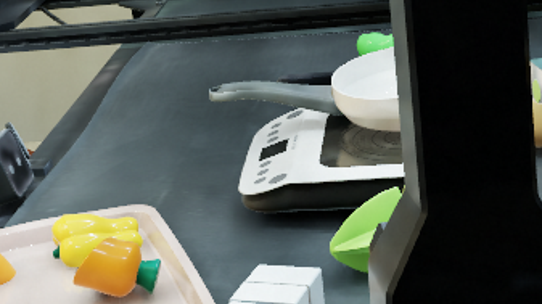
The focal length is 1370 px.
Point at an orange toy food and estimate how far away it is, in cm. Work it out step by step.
Location: (116, 275)
Opposite edges: (85, 258), (157, 278)
Apparent size = √((157 − 85)² + (278 − 258)²) = 75 px
True size ≈ 4.4 cm
Distance from the camera = focal length × true size / apparent size = 1370 × 4.4 / 75 = 80.4 cm
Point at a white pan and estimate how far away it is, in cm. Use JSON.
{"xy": [354, 100], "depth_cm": 91.1}
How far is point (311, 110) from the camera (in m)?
0.950
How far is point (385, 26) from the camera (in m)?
1.298
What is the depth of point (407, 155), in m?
0.468
